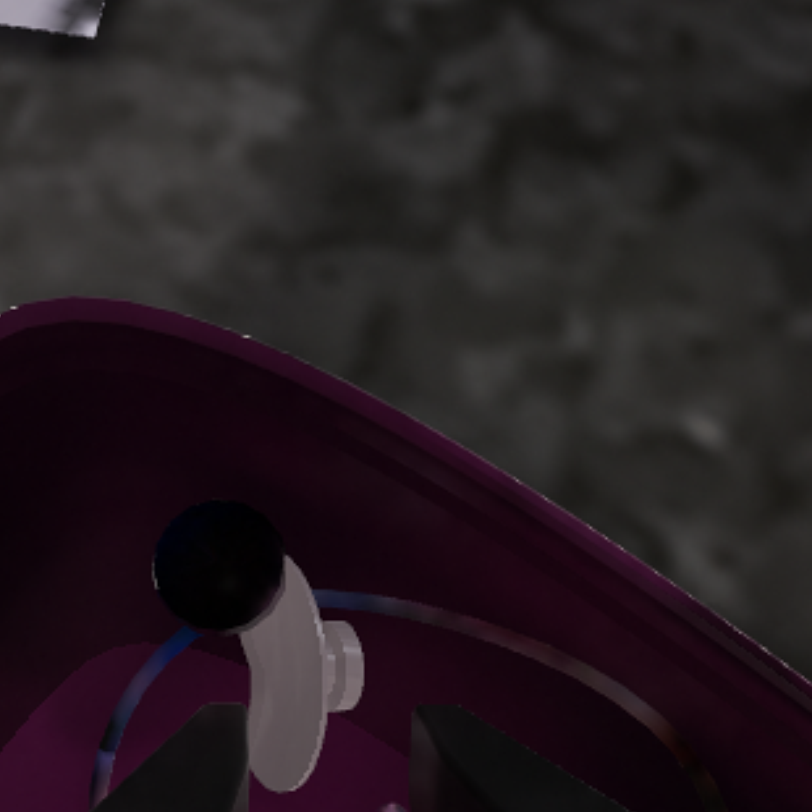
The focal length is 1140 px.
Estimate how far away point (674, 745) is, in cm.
11.0
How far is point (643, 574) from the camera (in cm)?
9.7
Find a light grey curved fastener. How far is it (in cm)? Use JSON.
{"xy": [289, 669], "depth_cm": 11.6}
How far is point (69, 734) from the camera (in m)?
0.122
